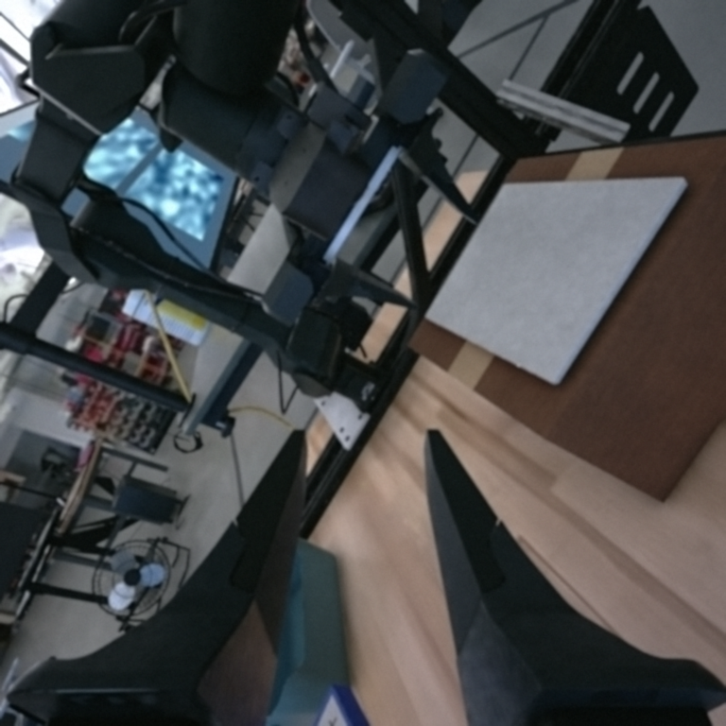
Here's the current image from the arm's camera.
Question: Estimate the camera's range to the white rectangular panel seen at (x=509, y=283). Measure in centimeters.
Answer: The camera is 33.0 centimeters from the white rectangular panel seen at (x=509, y=283).

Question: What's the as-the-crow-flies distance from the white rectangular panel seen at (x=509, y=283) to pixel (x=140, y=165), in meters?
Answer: About 0.982 meters, straight-line.

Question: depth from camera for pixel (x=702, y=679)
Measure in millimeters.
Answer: Depth: 67 millimeters.

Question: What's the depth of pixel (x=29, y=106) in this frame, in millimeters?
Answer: Its depth is about 916 millimeters.

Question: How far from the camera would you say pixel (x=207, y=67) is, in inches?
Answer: The depth is 9.7 inches.

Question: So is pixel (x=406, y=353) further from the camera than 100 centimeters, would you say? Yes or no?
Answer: No

